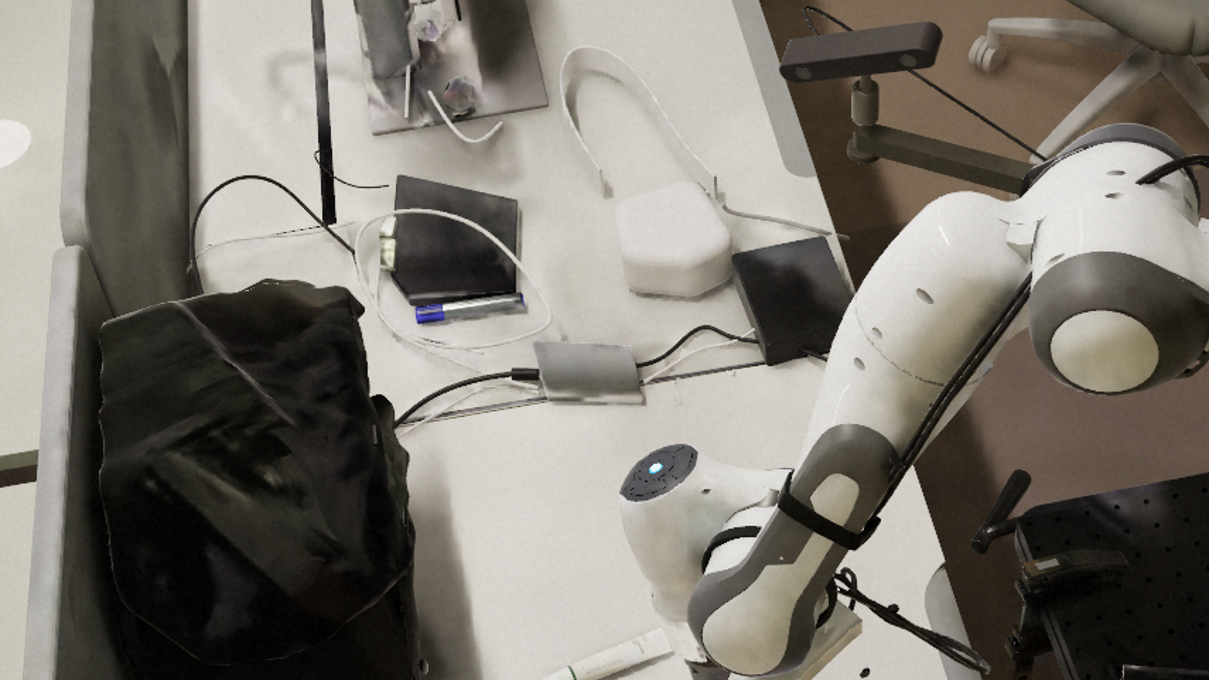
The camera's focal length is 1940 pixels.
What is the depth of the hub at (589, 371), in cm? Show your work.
Actual span ≈ 11.0 cm
Endpoints: (540, 370), (637, 373)
Span in the image = √((637 − 540)² + (373 − 370)²) = 97 px
Depth = focal length × actual span ÷ span in the image = 1940 × 11.0 ÷ 97 = 220.0 cm
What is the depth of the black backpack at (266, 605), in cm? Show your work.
Actual span ≈ 27.1 cm
Endpoints: (132, 676), (414, 528)
Span in the image = √((414 − 132)² + (676 − 528)²) = 318 px
Depth = focal length × actual span ÷ span in the image = 1940 × 27.1 ÷ 318 = 165.3 cm
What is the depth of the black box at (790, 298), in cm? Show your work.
Actual span ≈ 11.8 cm
Endpoints: (745, 312), (843, 282)
Span in the image = √((843 − 745)² + (312 − 282)²) = 102 px
Depth = focal length × actual span ÷ span in the image = 1940 × 11.8 ÷ 102 = 224.4 cm
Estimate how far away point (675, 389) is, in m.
2.17
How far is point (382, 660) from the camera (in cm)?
176.4
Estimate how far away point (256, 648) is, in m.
1.61
